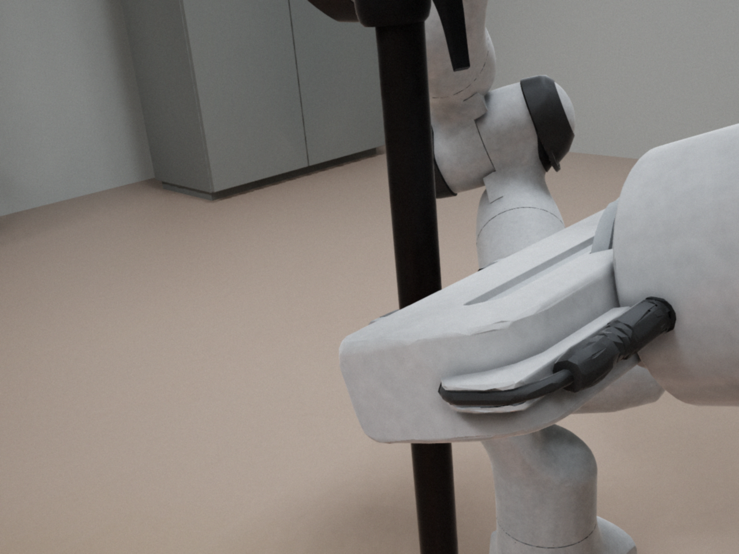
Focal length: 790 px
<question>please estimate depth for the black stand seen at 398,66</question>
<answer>12.4 inches</answer>
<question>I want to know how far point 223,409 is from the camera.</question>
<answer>57.8 inches</answer>
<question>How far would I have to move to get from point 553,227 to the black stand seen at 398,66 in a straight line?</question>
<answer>24.6 inches</answer>
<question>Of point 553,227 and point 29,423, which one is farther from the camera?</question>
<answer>Point 29,423</answer>
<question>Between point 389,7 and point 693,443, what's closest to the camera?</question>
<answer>Point 389,7</answer>
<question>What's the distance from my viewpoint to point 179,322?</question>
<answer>74.2 inches</answer>
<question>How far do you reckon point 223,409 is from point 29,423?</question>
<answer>14.6 inches</answer>
